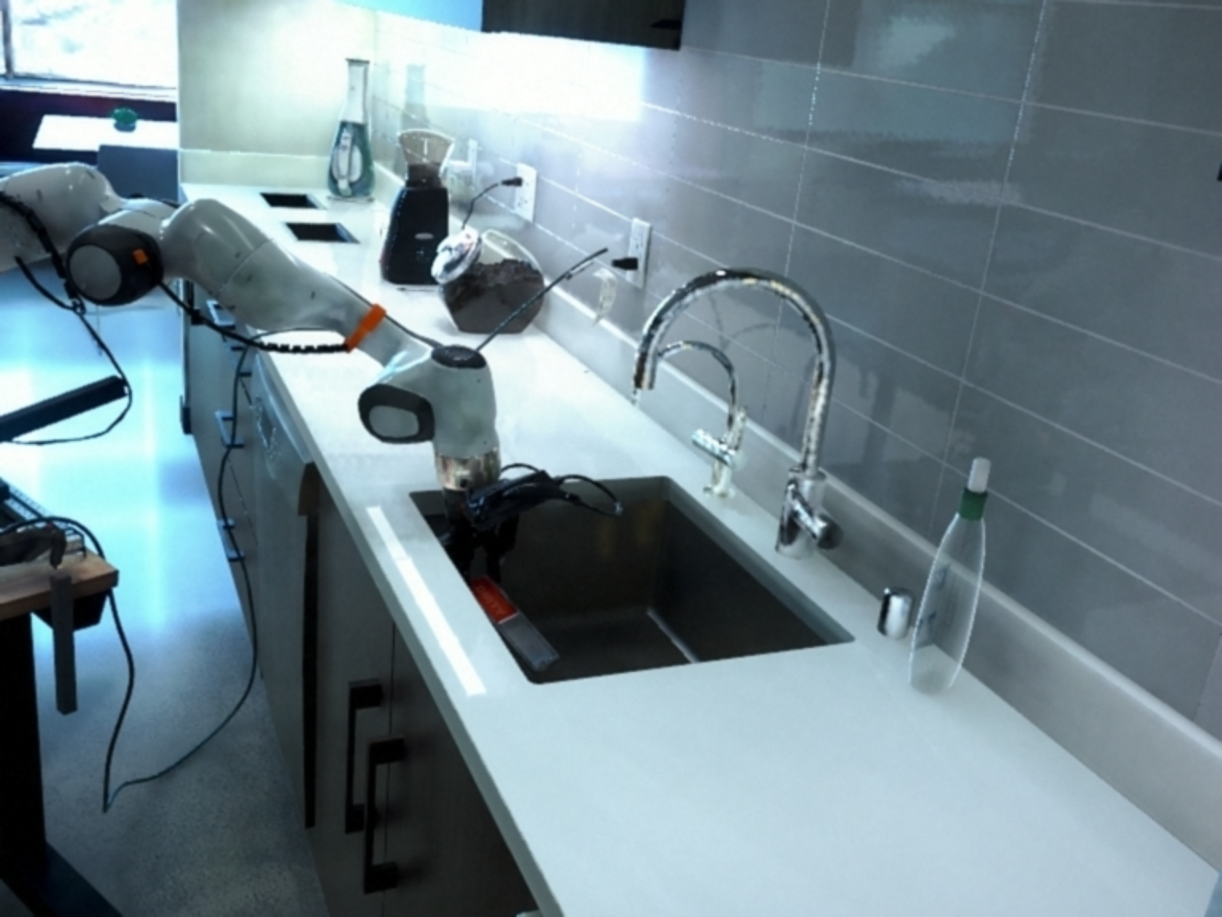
Operator: how long the soap bottle is?
Robot: about 0.27 m
Operator: Could you tell me the width of the soap bottle?
Robot: about 0.05 m
Operator: Distance from camera: which is greater, the soap bottle or the jar @ (462, 252)?
Robot: the jar
Operator: The soap bottle @ (936, 675) to the black coffee grinder @ (419, 234), how far?
Robot: about 1.86 m
